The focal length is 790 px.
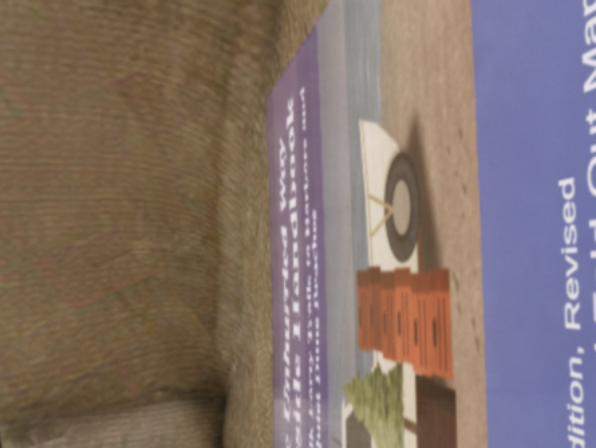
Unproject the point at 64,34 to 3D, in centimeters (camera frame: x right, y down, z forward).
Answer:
(-9.8, -8.0, 33.7)

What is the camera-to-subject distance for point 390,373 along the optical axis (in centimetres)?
13.9

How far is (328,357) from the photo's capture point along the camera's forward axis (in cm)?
18.7

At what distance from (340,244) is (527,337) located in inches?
3.46

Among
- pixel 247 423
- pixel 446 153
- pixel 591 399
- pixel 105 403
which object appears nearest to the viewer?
pixel 591 399

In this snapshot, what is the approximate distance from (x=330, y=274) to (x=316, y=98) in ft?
0.145

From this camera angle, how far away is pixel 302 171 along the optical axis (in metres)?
0.216

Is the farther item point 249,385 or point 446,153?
point 249,385

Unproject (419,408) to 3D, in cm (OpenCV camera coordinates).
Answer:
(1.9, 2.9, 12.4)

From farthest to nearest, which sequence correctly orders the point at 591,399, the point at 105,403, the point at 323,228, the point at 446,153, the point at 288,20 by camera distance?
the point at 105,403
the point at 288,20
the point at 323,228
the point at 446,153
the point at 591,399

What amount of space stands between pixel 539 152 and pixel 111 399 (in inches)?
16.04

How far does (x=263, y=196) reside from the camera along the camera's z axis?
1.036ft

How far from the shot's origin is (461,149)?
0.350ft

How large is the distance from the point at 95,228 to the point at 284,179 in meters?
0.192

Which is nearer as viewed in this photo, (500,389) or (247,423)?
(500,389)

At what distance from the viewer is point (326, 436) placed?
190 millimetres

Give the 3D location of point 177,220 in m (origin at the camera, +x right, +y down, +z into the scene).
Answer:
(-0.062, -0.002, 0.412)

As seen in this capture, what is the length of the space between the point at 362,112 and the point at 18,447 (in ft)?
1.136

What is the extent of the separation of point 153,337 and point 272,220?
0.216 metres

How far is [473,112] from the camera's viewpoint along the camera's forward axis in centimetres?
10.3

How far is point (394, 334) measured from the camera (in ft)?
0.449

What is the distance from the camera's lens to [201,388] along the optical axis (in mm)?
479

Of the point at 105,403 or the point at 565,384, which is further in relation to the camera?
the point at 105,403
